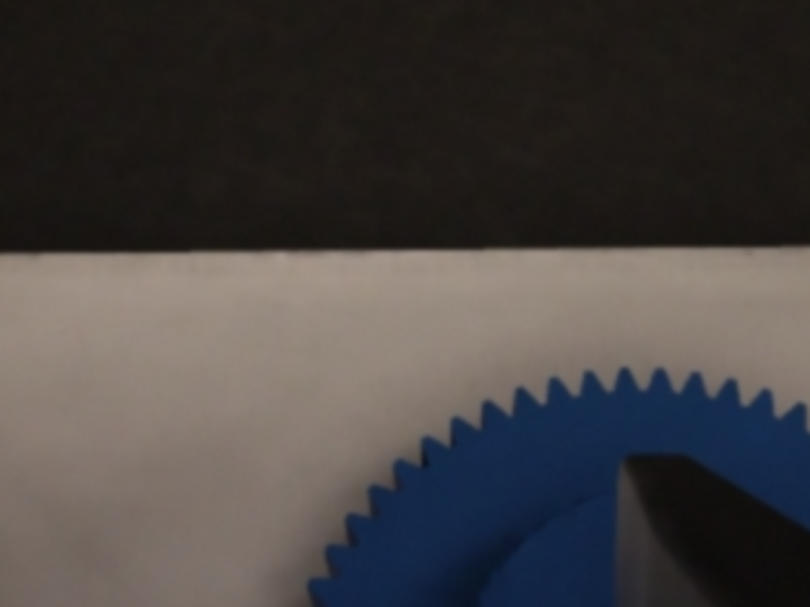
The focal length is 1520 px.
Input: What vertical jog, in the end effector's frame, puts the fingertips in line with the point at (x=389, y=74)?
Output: 1.2 cm up
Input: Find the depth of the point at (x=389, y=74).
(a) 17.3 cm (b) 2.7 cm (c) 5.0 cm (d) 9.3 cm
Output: a
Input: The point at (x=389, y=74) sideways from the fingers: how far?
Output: 0.5 cm right
